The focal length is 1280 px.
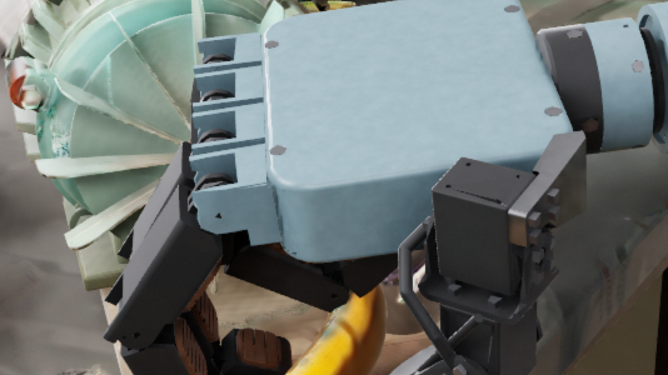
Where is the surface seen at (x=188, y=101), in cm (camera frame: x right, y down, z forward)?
(-5.8, -3.4, 50.4)

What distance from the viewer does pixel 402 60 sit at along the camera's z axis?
418mm

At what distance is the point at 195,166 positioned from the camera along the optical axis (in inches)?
15.35

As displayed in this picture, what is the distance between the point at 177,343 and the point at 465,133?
0.377ft

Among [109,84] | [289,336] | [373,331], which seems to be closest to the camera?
[373,331]

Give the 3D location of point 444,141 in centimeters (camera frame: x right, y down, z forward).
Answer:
(3.2, -1.3, 37.6)

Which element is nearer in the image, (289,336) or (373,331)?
(373,331)

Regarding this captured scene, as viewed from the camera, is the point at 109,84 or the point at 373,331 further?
the point at 109,84

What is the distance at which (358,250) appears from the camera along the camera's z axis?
38.1cm

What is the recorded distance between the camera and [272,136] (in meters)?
0.390

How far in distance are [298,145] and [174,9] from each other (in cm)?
15.2

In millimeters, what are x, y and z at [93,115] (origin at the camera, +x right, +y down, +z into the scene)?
(-94, -28, 499)

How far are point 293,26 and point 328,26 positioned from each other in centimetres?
1.3

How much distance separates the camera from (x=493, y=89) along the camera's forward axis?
1.302 ft

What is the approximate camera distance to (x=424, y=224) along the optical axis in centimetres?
36.2

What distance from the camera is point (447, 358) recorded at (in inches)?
14.34

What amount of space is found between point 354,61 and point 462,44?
3.6 centimetres

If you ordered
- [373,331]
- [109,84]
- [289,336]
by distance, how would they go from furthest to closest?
1. [289,336]
2. [109,84]
3. [373,331]

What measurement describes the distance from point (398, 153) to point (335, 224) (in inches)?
1.09

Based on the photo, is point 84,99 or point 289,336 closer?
point 84,99

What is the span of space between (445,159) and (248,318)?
0.700ft

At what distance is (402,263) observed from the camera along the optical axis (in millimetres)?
364

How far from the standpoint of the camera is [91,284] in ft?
1.913
